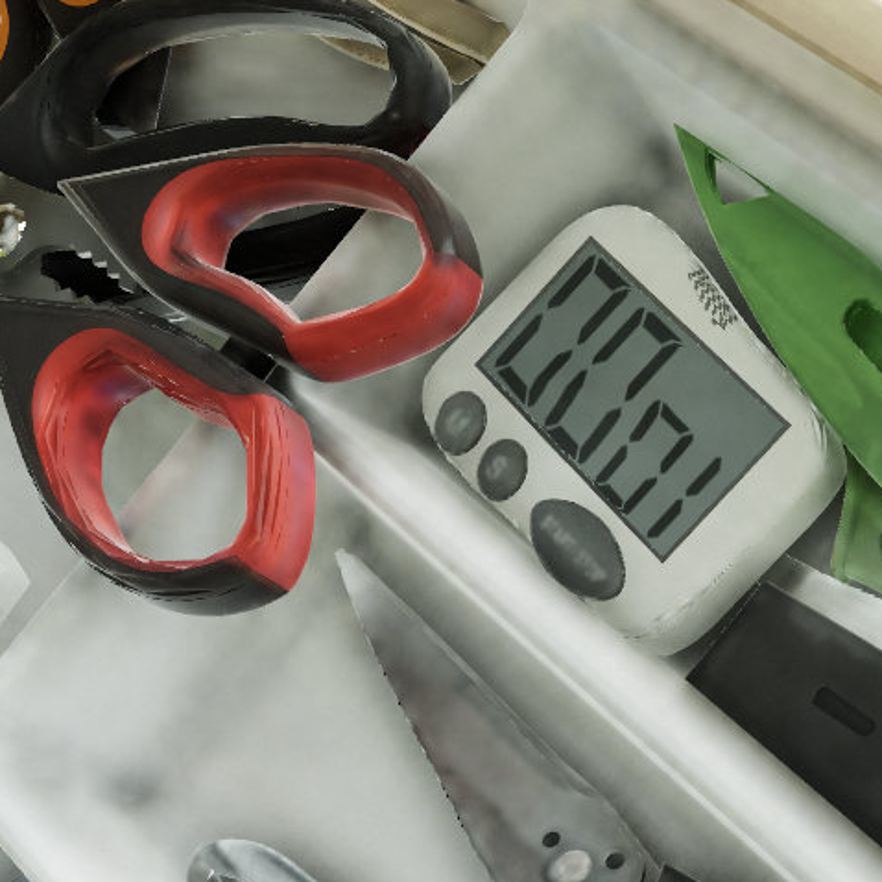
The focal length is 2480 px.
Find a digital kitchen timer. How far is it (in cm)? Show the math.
Position in the image: (539, 416)
Edge pixels: (527, 538), (744, 321)
Size in pixels = √((744 − 527)² + (538 − 321)²) = 307 px
Actual size ≈ 5.7 cm
Distance = focal length × actual size / size in pixels = 2480 × 5.7 / 307 = 46.0 cm
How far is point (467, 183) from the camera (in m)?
0.470
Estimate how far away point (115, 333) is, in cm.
46.4
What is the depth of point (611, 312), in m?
0.472
